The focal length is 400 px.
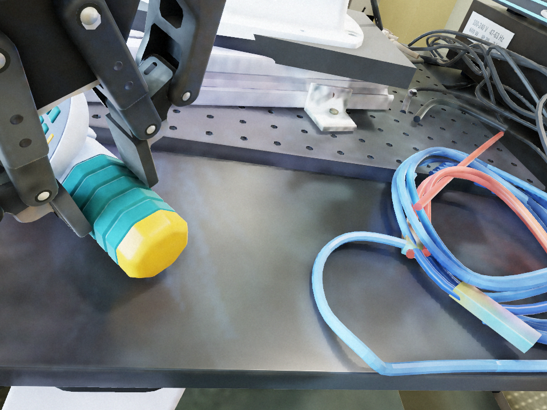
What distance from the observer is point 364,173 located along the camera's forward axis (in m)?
0.31

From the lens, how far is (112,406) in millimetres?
175

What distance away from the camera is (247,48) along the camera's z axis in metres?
0.30

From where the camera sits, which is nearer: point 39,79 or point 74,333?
point 39,79

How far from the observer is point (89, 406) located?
0.568 feet

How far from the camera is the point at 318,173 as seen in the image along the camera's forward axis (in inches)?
11.87

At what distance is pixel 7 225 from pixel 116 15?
0.14 meters

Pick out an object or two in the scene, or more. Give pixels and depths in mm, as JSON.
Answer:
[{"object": "blue cable", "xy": [318, 273], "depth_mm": 213}]

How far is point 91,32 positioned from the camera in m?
0.10

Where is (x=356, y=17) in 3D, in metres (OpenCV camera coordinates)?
(0.089, -0.200, 0.422)

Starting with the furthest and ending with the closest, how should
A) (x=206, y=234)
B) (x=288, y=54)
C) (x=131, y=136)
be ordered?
(x=288, y=54)
(x=206, y=234)
(x=131, y=136)

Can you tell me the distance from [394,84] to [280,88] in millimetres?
96

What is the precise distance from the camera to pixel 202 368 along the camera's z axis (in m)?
0.17

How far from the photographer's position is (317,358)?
181mm

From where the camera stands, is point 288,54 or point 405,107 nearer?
point 288,54

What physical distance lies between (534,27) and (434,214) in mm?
347

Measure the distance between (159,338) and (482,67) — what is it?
1.623ft

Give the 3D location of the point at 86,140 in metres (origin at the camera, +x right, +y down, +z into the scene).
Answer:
(-0.091, -0.031, 0.195)
